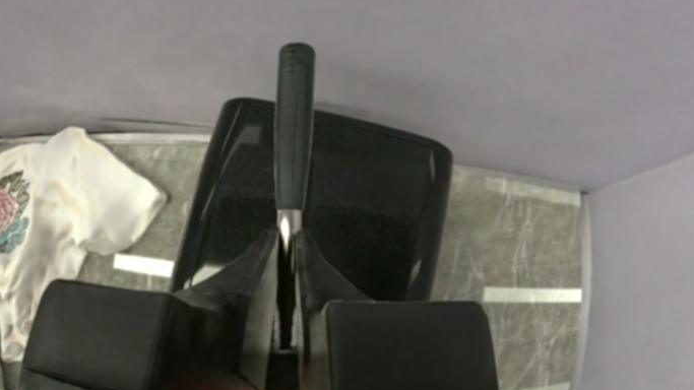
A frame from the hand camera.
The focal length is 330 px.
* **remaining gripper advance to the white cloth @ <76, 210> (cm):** 14
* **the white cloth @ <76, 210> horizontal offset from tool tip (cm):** 31 left
